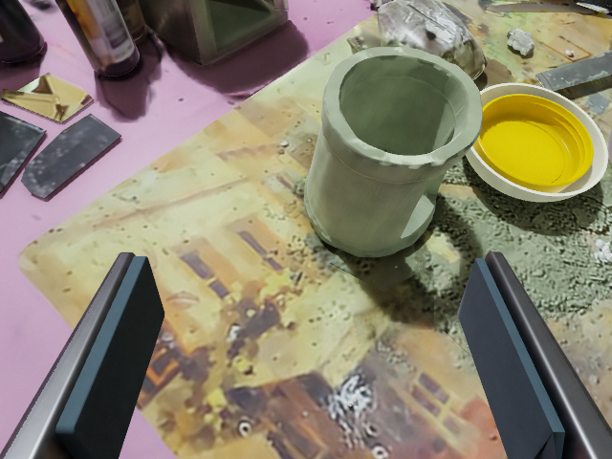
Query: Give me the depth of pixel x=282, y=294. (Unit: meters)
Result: I'd estimate 0.220 meters.
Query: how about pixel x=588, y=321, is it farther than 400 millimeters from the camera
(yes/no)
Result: no
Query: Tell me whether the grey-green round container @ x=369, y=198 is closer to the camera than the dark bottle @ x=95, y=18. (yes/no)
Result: yes
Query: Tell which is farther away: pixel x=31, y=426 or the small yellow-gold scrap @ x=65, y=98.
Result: The small yellow-gold scrap @ x=65, y=98 sits farther back.
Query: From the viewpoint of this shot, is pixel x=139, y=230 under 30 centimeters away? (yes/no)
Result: yes
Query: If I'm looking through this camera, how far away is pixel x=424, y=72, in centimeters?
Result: Roughly 19.9 centimeters.
